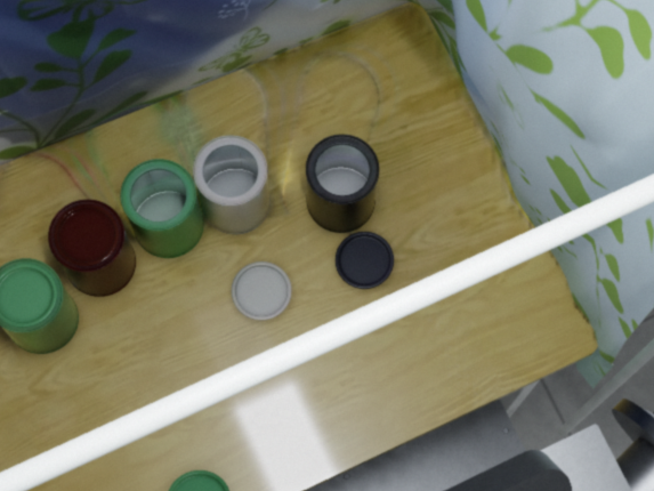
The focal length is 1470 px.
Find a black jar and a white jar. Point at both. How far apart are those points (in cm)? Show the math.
Black jar: pixel (332, 174), depth ≈ 218.4 cm
White jar: pixel (229, 178), depth ≈ 217.3 cm
Gap in the image plane ≈ 15.2 cm
Depth gap = 218.4 - 217.3 = 1.1 cm
Total distance = √(gap in the image plane² + depth gap²) = √(15.2² + 1.1²) = 15.2 cm
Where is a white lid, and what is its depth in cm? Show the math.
Location: (257, 294)
Opposite edges: (240, 311), (282, 269)
Apparent span = √((282 - 240)² + (311 - 269)²) = 59 px
Physical span ≈ 8.7 cm
Distance = focal length · physical span / apparent span = 1470 · 8.7 / 59 = 216.8 cm
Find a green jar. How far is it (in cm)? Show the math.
Location: (27, 338)
Opposite edges: (5, 331), (60, 280)
Apparent span = √((60 - 5)² + (331 - 280)²) = 75 px
Physical span ≈ 9.9 cm
Distance = focal length · physical span / apparent span = 1470 · 9.9 / 75 = 194.0 cm
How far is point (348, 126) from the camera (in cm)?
220.7
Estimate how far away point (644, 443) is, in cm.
145.5
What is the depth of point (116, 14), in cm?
184.3
